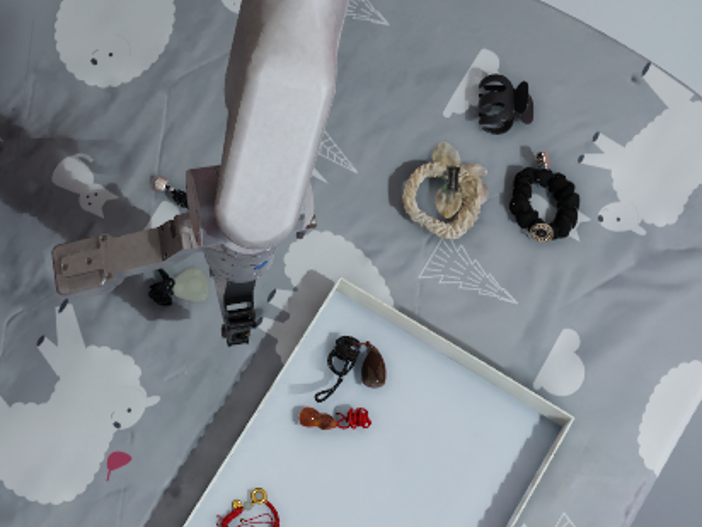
Report the point-to-point distance between the red string bracelet located at (259,497) and pixel (256,237). Round it. Answer in a sentence.
=> Pixel (256,237) lies at a distance from the red string bracelet located at (259,497) of about 0.4 m.
If I'm looking through this camera, how far away is the brown pendant located at (345,350)? Round it. Answer in a sentence.
=> The depth of the brown pendant located at (345,350) is 2.0 m.
how far away is pixel (266,437) from the camera in this shot
Round it. Answer in a sentence.
=> The camera depth at pixel (266,437) is 2.0 m.
